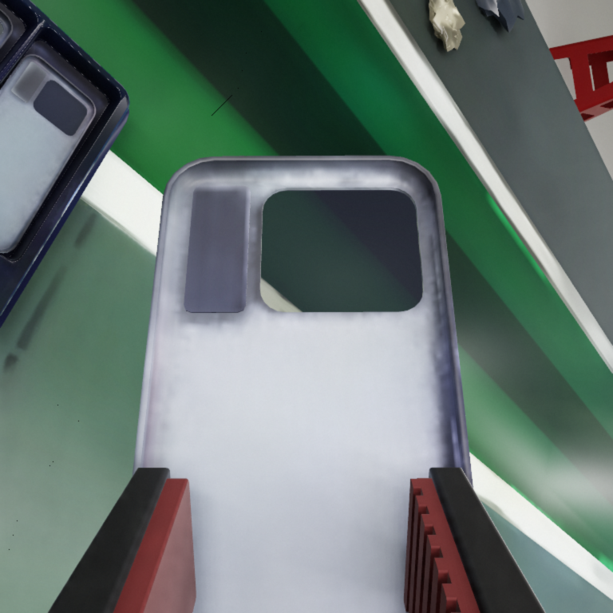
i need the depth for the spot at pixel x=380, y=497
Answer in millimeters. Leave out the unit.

99

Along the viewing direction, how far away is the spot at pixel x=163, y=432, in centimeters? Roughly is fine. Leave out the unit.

10

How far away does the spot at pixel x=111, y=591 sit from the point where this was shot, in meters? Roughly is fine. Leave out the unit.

0.06

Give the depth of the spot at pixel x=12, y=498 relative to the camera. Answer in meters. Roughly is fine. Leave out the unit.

0.39

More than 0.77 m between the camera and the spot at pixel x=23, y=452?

No

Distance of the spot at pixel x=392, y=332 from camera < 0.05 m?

No

